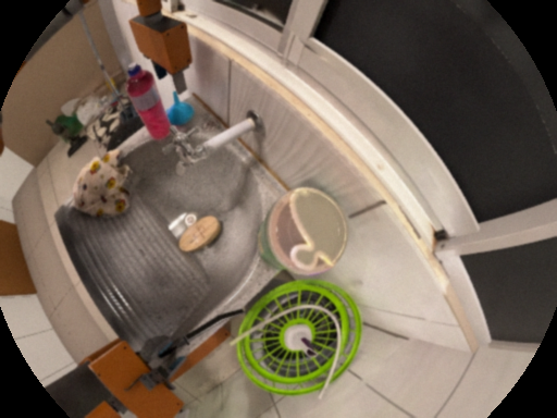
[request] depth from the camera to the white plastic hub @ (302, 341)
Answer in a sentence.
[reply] I'd say 56.0 cm.
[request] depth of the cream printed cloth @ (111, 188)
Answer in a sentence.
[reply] I'd say 40.0 cm.
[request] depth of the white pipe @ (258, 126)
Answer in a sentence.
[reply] I'd say 35.3 cm.
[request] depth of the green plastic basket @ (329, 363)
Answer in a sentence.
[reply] I'd say 62.5 cm.
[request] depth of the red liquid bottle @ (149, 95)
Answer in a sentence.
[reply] I'd say 29.2 cm.
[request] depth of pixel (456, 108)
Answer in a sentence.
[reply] I'd say 14.0 cm.
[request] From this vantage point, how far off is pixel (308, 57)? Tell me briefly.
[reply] Depth: 22.1 cm.
